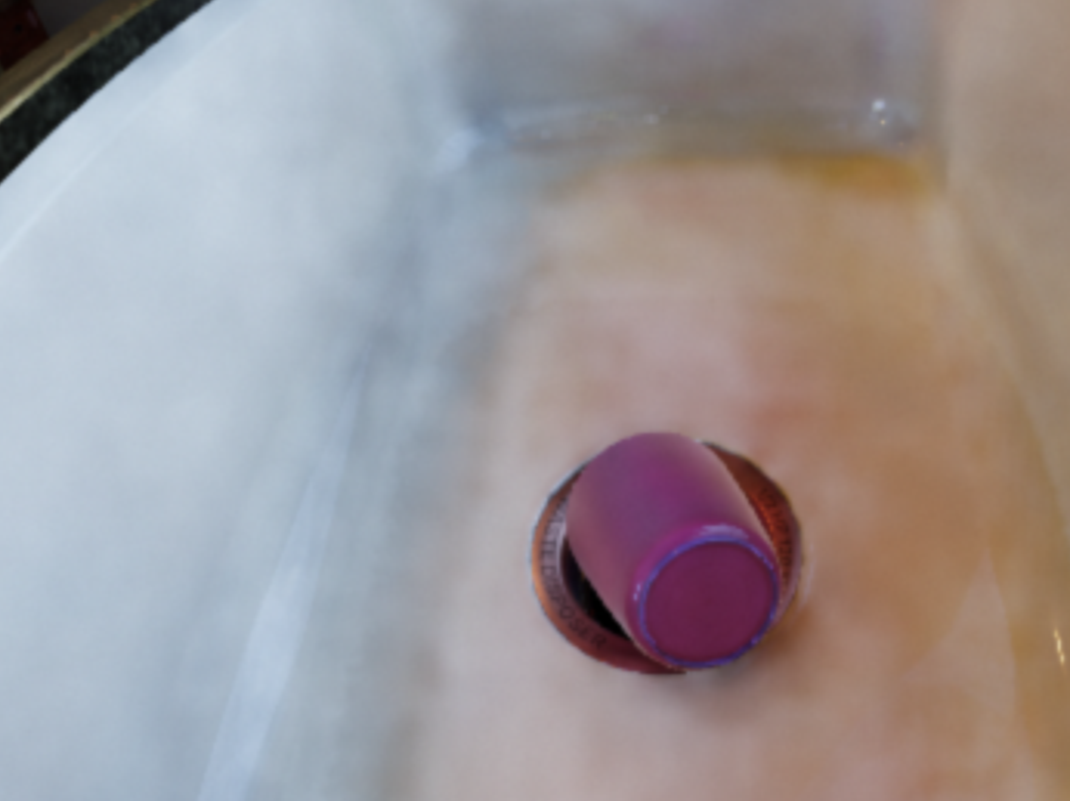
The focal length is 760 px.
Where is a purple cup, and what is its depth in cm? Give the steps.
Pixel: (712, 586)
Edge pixels: (602, 599), (747, 502)
Apparent size = √((747 − 602)² + (599 − 502)²) = 174 px
Real size ≈ 6.2 cm
Depth = focal length × real size / apparent size = 760 × 6.2 / 174 = 27.1 cm
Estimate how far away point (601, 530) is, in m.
0.28
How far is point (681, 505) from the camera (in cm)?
25.2
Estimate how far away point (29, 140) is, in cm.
19.9
